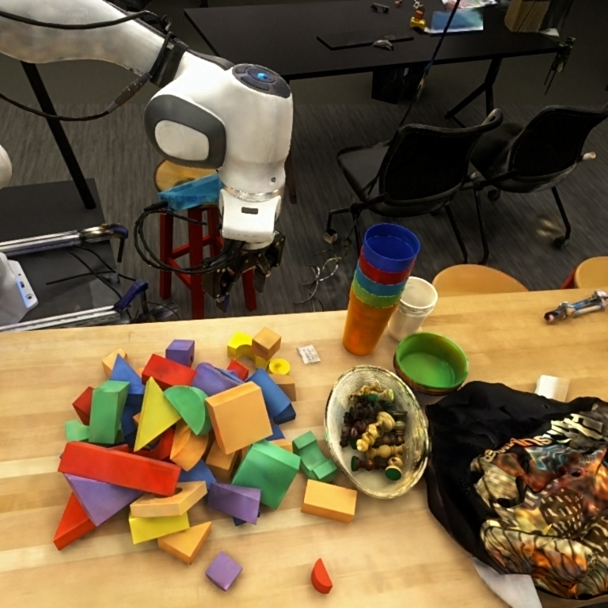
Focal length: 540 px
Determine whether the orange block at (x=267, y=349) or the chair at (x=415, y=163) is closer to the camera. orange block
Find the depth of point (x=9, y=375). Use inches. 35.4
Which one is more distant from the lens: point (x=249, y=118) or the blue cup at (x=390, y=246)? blue cup at (x=390, y=246)
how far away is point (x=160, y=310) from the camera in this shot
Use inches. 50.7
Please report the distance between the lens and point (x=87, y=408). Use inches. 31.1
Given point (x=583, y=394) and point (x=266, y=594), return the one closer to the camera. point (x=266, y=594)
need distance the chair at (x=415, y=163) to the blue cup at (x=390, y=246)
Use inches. 51.5
